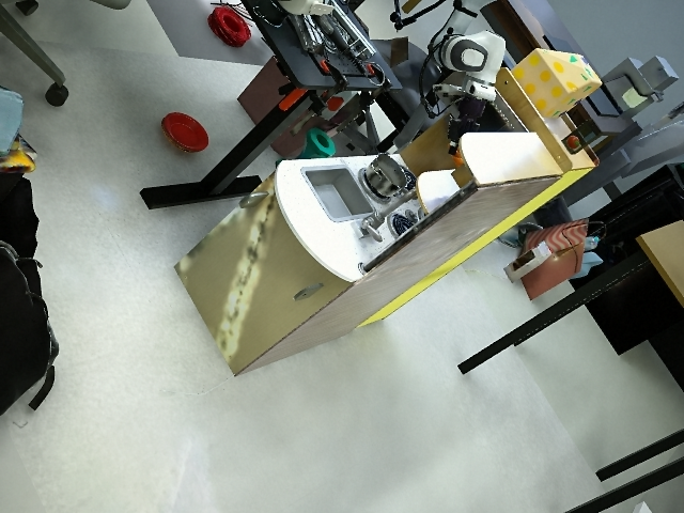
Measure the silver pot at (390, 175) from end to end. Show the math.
Actual span ~ 11.9 cm
Edge pixels: (372, 162), (400, 190)
Span in the image = sqrt((400 - 372)**2 + (190 - 162)**2) = 40 px
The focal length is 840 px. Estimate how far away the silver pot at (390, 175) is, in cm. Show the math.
Depth = focal length * actual span / span in the image = 840 * 11.9 / 40 = 249.9 cm
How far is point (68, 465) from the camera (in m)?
1.978
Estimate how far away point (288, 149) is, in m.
3.389
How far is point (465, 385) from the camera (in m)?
3.423
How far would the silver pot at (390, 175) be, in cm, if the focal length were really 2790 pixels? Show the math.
Depth = focal length * actual span / span in the image = 2790 * 11.9 / 40 = 830.0 cm
